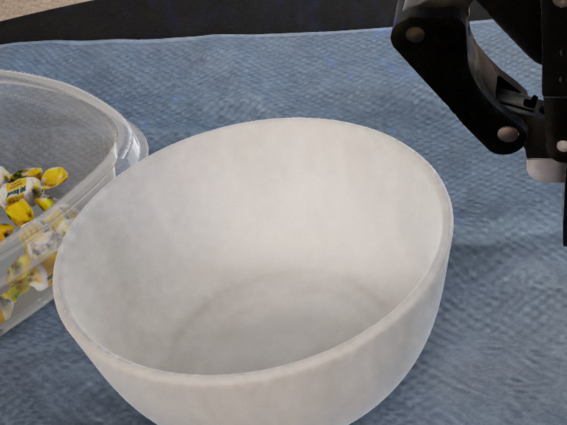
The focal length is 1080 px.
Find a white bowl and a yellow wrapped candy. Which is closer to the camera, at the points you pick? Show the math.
White bowl: pixel (178, 281), depth ≈ 49.3 cm
Yellow wrapped candy: pixel (24, 213), depth ≈ 56.3 cm
Depths: 49.3 < 56.3
Closer to the camera: white bowl
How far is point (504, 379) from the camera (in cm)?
45.4
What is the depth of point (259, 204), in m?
0.507
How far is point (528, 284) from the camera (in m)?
0.493
